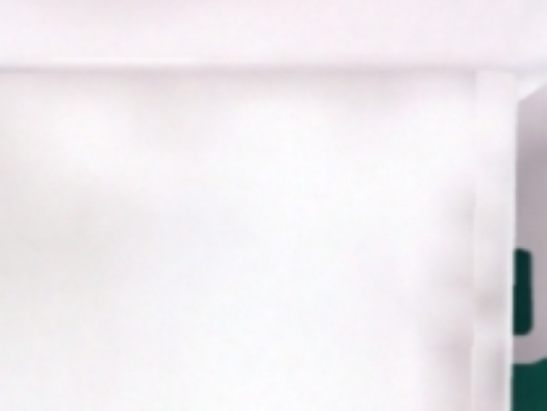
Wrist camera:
<question>Report the depth value at the spot at pixel (x=273, y=226). Report lengths in centimetres.</question>
<answer>The spot at pixel (x=273, y=226) sits about 9.0 centimetres away.</answer>
<question>Estimate how far from the lens the spot at pixel (x=194, y=354) is. Report lengths in centimetres.</question>
<answer>Depth: 9.0 centimetres.</answer>
<question>Estimate how far from the lens the spot at pixel (x=226, y=119) is. Report lengths in centimetres.</question>
<answer>I'd say 9.1 centimetres.</answer>
<question>Estimate the distance between the camera and the spot at pixel (x=260, y=119). Report lengths in centimetres.</question>
<answer>Somewhere near 9.1 centimetres.</answer>
<question>Tell me the distance from the viewpoint to the spot at pixel (x=268, y=291). Report lengths in centimetres.</question>
<answer>Roughly 9.0 centimetres.</answer>
